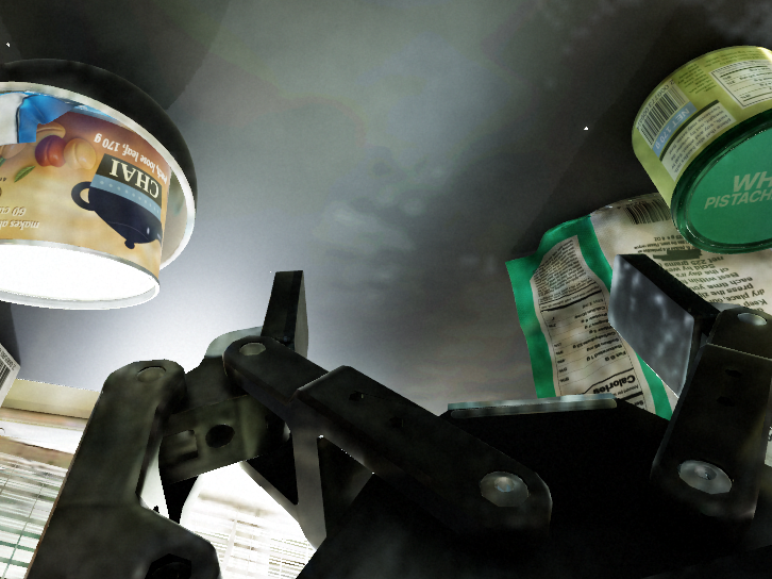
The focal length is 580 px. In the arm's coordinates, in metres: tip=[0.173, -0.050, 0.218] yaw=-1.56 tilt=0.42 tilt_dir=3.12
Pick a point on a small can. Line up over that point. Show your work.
Small can: pixel (96, 161)
Spot straight below the gripper: (403, 43)
Gap right in the image ~ -0.131 m
Gap up in the image ~ -0.010 m
Image right, in the arm's axes = (cos(yaw), sin(yaw)) = (cos(-1.56), sin(-1.56)) = (0.011, -1.000)
Image up, in the arm's axes = (-sin(yaw), cos(yaw)) = (1.000, 0.011)
Move = gap right * image right + gap up * image up = -0.131 * (0.011, -1.000) + (-0.010) * (1.000, 0.011) = (-0.011, 0.131) m
Target = tip + move = (0.173, -0.050) + (-0.011, 0.131) = (0.162, 0.081) m
Length of the move = sqrt((-0.011)**2 + 0.131**2) = 0.131 m
Lined up to begin with (within 0.02 m)? 0.131 >= 0.02, so no
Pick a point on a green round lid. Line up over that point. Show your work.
Green round lid: pixel (727, 199)
Spot straight below the gripper: (403, 43)
Gap right in the image ~ 0.150 m
Gap up in the image ~ -0.053 m
Image right, in the arm's axes = (cos(yaw), sin(yaw)) = (cos(-1.56), sin(-1.56)) = (0.011, -1.000)
Image up, in the arm's axes = (-sin(yaw), cos(yaw)) = (1.000, 0.011)
Move = gap right * image right + gap up * image up = 0.150 * (0.011, -1.000) + (-0.053) * (1.000, 0.011) = (-0.051, -0.151) m
Target = tip + move = (0.173, -0.050) + (-0.051, -0.151) = (0.122, -0.201) m
Length of the move = sqrt((-0.051)**2 + (-0.151)**2) = 0.159 m
Lined up to begin with (within 0.02 m)? 0.159 >= 0.02, so no
